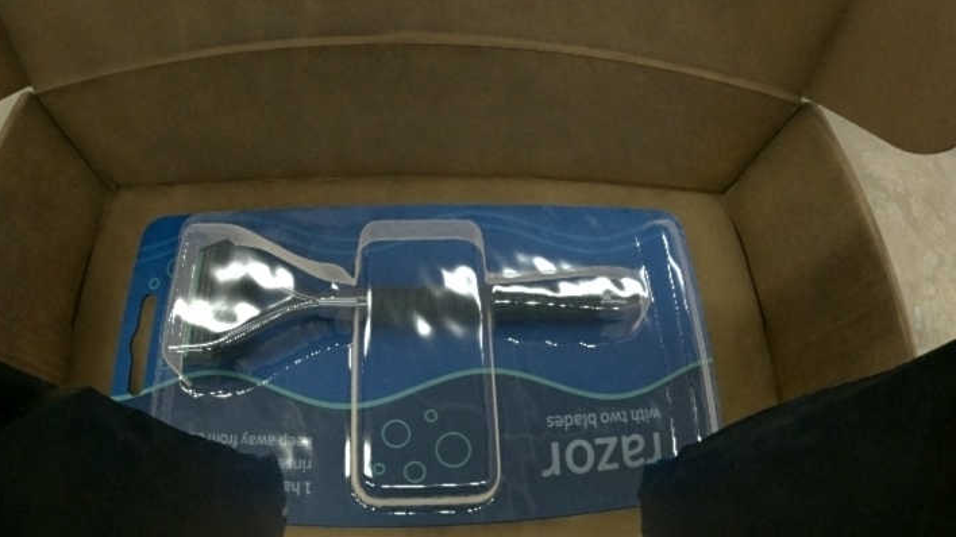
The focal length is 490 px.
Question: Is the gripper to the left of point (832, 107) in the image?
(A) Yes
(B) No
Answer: A

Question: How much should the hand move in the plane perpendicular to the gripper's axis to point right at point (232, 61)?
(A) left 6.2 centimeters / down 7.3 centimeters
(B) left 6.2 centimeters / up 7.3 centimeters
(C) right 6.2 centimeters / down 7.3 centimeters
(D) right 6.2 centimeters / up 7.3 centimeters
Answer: B

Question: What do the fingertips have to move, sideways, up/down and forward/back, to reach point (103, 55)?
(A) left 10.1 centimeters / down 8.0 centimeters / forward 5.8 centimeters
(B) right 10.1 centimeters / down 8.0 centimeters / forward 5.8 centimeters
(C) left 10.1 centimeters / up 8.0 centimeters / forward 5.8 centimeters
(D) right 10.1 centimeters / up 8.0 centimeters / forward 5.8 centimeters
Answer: C

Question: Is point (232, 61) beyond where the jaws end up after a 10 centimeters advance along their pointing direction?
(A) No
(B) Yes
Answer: A

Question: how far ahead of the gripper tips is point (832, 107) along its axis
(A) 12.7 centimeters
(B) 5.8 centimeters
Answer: B

